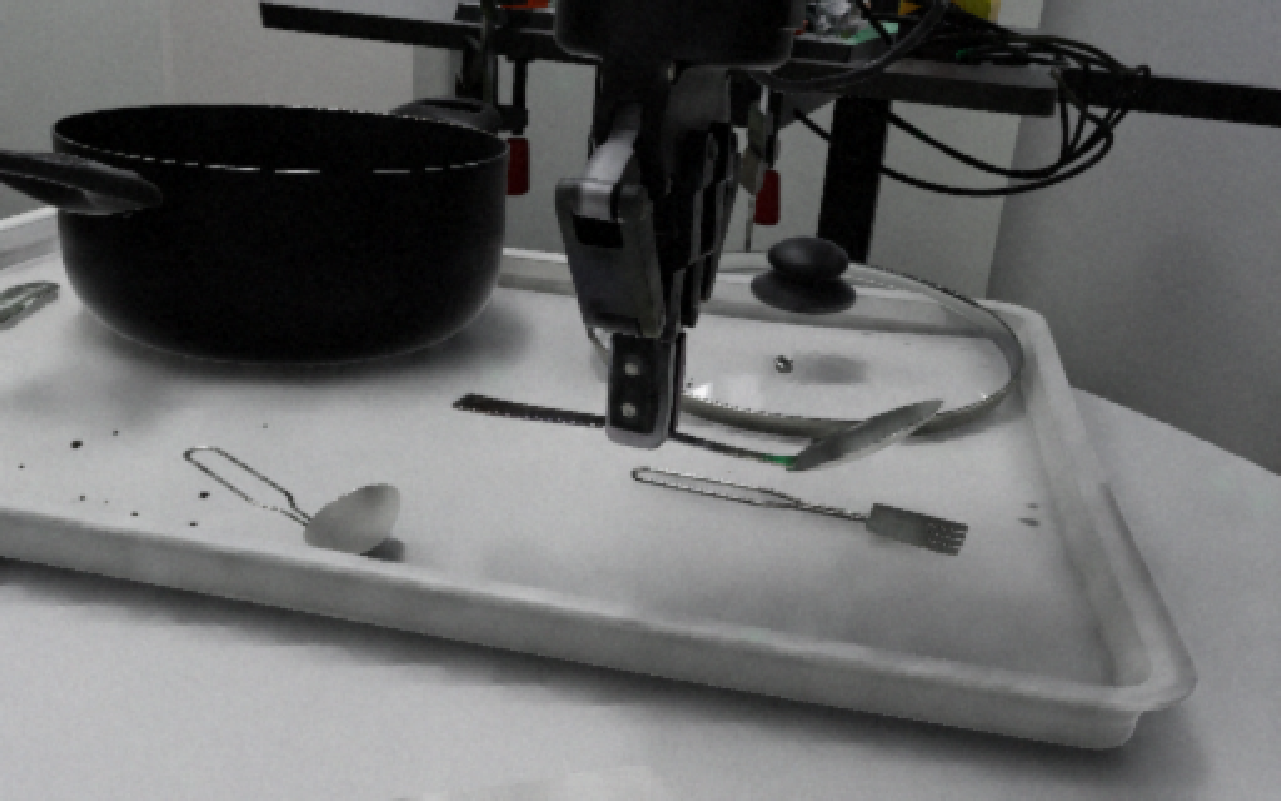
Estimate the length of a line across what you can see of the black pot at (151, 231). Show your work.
Physical size ≈ 22.4 cm
Edges: (60, 240), (505, 226)
Size in the image = sqrt((505 - 60)^2 + (240 - 226)^2) = 445 px
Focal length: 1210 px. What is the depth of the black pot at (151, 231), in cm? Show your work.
Depth = focal length * physical size / size in the image = 1210 * 22.4 / 445 = 60.9 cm
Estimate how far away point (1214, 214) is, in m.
2.056
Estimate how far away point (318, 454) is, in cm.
52.2
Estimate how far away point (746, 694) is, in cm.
38.4
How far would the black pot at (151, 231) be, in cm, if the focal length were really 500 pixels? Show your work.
Depth = focal length * physical size / size in the image = 500 * 22.4 / 445 = 25.2 cm
